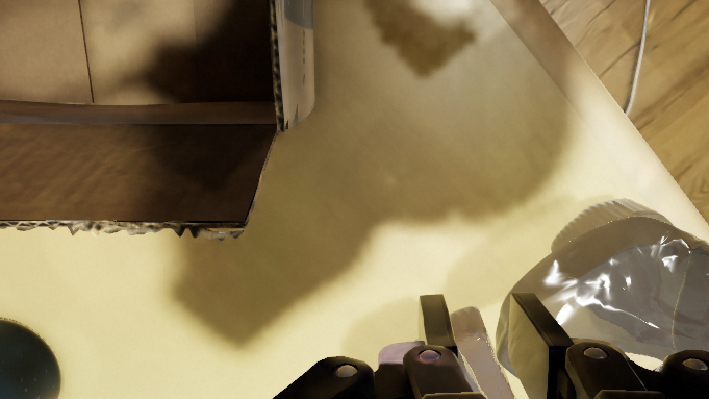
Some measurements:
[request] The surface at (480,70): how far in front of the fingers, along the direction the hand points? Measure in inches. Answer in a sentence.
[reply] The approach depth from the fingertips to the surface at (480,70) is about 9.2 inches.
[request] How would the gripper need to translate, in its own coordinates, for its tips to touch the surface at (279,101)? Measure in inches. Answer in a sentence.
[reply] The TCP reaches the surface at (279,101) after a tool-frame translation of 2.3 inches to the left, 2.6 inches up and 0.6 inches forward.
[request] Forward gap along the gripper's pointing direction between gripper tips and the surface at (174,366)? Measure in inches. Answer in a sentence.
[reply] Measured along the approach axis, the fingertips are short of the surface at (174,366) by 9.5 inches.
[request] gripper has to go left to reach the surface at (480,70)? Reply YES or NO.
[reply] NO
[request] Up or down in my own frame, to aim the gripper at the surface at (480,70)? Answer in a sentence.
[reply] In the gripper's own frame, pointing straight at the surface at (480,70) requires the gripper to move up.
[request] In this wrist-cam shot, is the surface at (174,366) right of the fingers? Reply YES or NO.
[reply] NO
